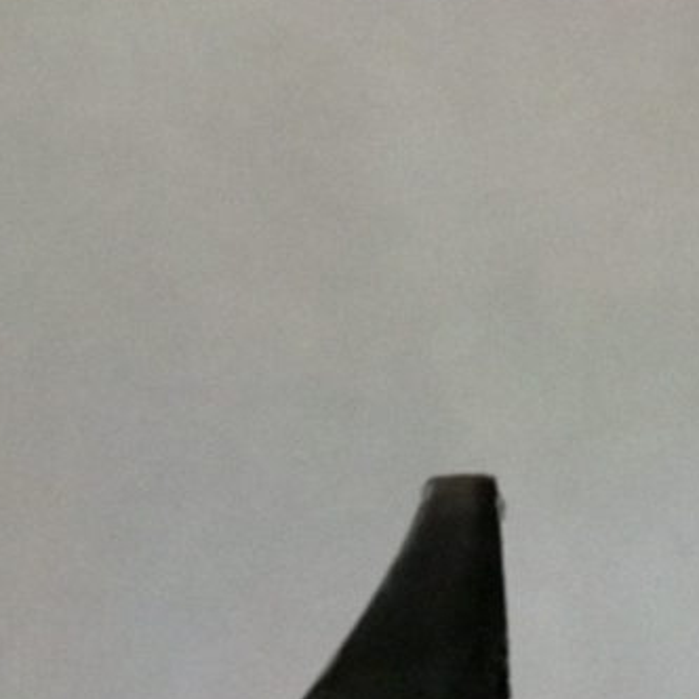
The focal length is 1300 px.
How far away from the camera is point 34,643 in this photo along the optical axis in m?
0.394

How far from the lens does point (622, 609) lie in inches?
15.07

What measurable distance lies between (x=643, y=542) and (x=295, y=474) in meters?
0.107

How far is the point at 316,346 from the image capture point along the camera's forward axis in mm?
405

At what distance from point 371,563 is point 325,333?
7.2cm

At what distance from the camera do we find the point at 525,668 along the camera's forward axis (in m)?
0.382

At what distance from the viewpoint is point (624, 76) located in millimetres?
414

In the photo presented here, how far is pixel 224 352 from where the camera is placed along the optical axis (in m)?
0.406

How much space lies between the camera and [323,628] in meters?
0.389

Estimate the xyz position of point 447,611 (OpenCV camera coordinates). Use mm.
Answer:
(7, 19, 94)

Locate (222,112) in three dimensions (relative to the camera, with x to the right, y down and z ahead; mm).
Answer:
(-41, -76, 421)

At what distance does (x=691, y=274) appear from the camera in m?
0.400

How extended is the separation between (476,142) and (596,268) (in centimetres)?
5.6

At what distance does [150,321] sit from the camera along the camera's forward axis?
1.346 feet

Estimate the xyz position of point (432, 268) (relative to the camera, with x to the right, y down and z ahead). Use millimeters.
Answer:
(26, -25, 407)
